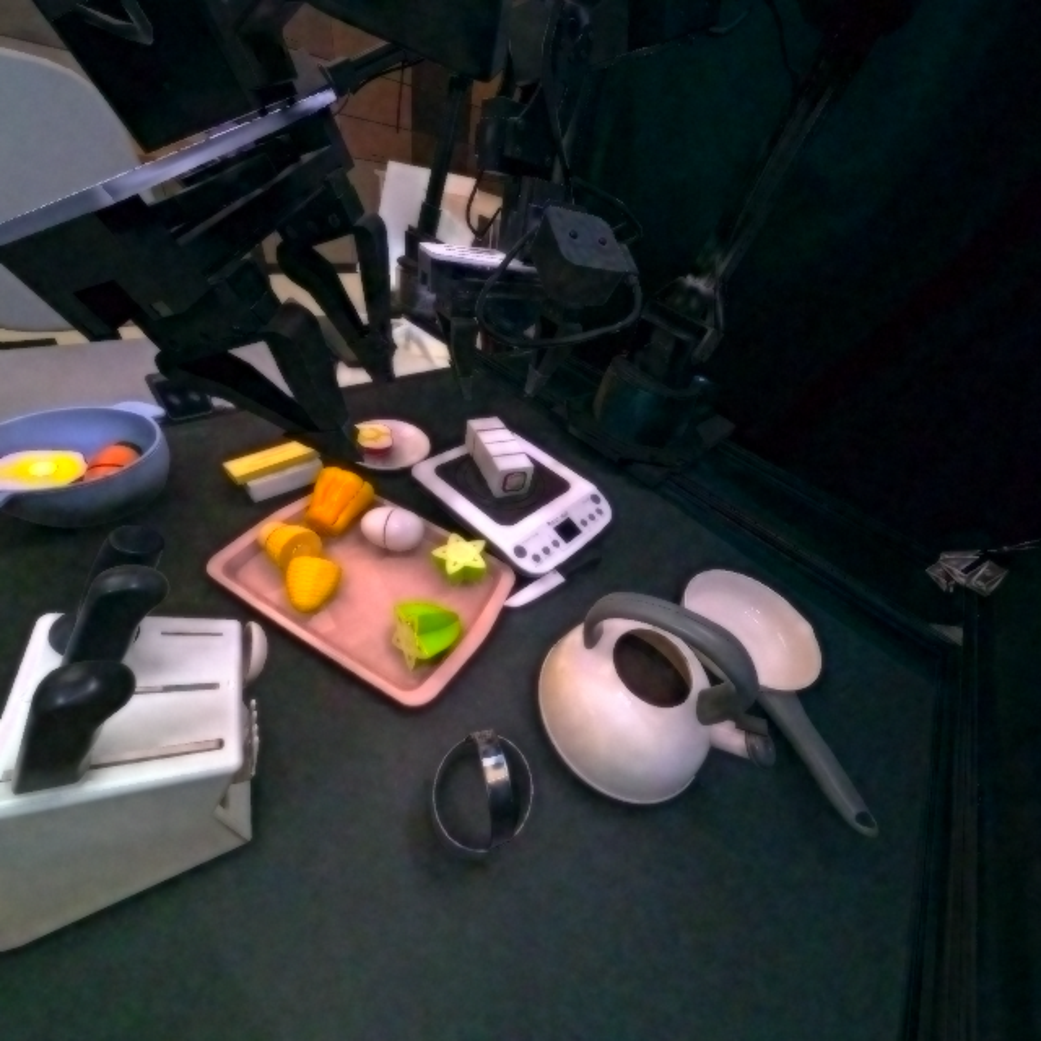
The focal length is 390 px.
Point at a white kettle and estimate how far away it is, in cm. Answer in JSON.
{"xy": [615, 708], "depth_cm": 23.6}
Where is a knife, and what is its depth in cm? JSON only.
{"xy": [59, 705], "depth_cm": 9.4}
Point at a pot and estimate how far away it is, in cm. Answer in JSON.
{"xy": [31, 435], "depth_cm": 33.9}
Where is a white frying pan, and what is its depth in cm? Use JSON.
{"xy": [778, 648], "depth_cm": 36.4}
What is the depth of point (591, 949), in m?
0.207
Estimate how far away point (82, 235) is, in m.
0.090
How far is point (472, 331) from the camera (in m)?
0.305
